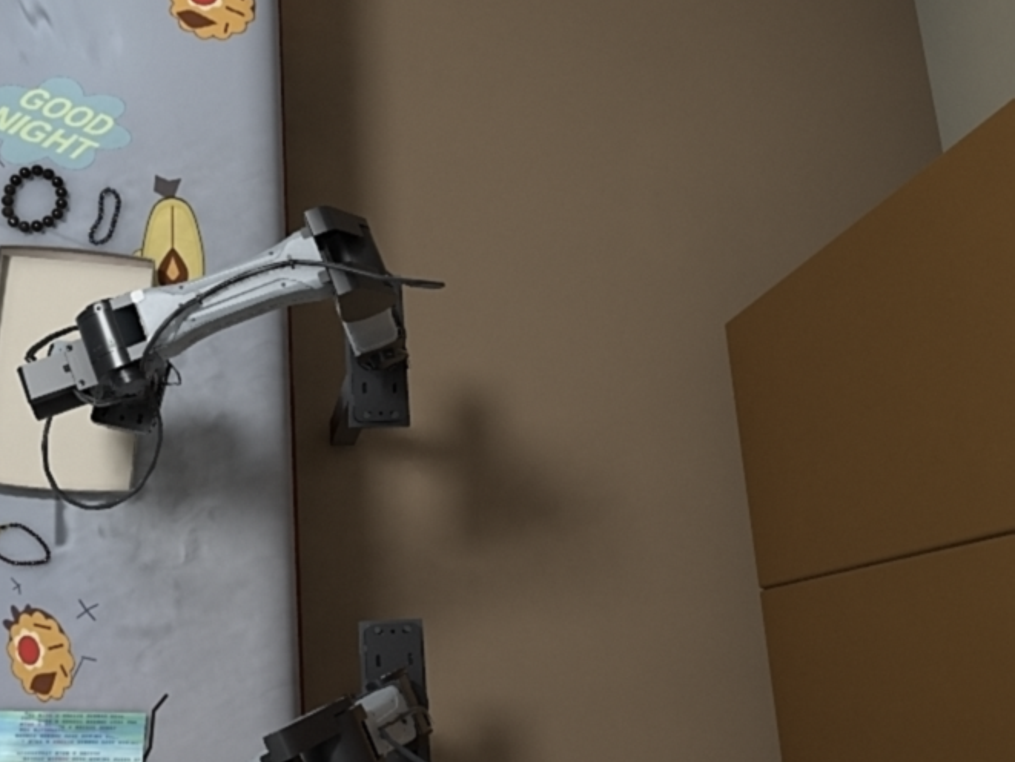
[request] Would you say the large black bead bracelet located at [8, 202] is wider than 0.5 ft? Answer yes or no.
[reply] no
